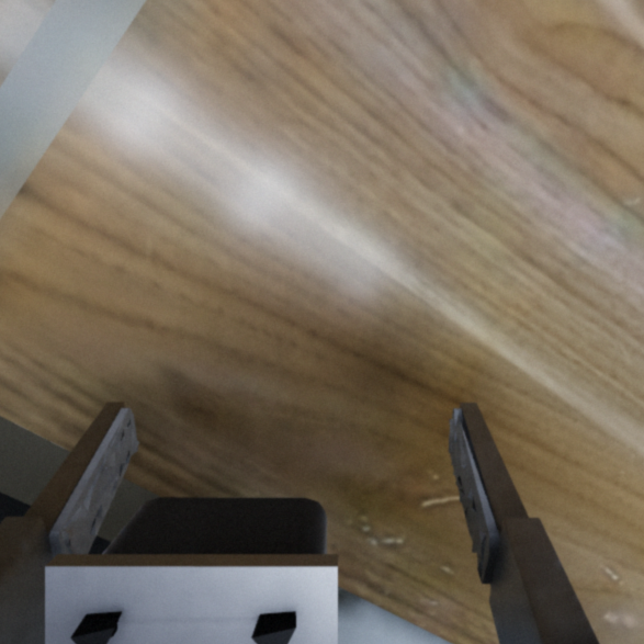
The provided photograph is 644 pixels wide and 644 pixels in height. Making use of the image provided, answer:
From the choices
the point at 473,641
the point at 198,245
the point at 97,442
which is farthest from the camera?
the point at 473,641

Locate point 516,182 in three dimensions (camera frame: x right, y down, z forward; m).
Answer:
(0.063, -0.046, 0.164)

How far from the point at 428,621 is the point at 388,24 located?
0.22 m

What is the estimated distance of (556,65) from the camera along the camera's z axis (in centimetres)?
15.2

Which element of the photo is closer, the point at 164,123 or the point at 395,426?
the point at 164,123

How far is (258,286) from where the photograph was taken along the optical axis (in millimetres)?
169

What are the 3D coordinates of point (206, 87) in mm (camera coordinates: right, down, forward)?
(-33, -68, 146)

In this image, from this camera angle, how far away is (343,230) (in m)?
0.17

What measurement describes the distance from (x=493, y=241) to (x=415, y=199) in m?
0.03

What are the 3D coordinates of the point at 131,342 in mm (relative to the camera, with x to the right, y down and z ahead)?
(-60, 5, 172)

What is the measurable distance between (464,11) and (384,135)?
0.04 m

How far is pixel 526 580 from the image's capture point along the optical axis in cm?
9.6

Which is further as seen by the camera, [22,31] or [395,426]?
[395,426]

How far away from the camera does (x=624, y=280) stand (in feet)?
0.59

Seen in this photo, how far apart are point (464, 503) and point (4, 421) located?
1.21 metres

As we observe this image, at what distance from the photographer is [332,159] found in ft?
0.51

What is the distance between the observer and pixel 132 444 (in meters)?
0.15

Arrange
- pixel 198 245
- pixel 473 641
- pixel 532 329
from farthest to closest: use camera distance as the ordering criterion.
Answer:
pixel 473 641 → pixel 532 329 → pixel 198 245

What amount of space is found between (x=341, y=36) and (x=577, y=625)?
146 millimetres

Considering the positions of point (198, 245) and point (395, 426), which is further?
point (395, 426)

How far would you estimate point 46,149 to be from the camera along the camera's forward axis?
14.8cm

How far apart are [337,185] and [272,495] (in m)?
0.11

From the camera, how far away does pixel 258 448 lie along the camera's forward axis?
0.623 ft
